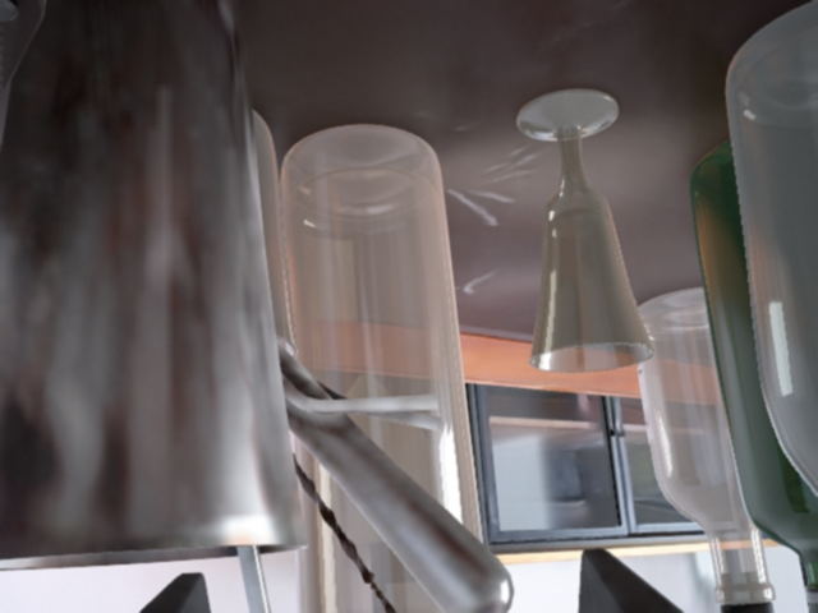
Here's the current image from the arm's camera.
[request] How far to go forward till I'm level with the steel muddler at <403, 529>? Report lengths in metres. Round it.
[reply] 0.14
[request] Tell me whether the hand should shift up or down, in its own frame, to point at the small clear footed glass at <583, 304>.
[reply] down
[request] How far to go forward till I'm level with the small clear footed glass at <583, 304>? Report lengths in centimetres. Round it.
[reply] 20
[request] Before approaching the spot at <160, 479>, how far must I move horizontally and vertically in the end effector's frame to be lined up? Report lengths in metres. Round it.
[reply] 0.05 to the left, 0.03 down
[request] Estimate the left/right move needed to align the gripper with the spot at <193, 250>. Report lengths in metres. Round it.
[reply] 0.05 to the left
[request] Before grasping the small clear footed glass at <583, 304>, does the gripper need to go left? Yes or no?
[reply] No.
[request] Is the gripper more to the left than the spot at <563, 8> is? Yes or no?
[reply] Yes.
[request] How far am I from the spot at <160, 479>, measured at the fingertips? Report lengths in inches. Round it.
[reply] 4
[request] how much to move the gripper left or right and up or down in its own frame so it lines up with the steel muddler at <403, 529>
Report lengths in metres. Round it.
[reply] 0.01 to the right, 0.10 down
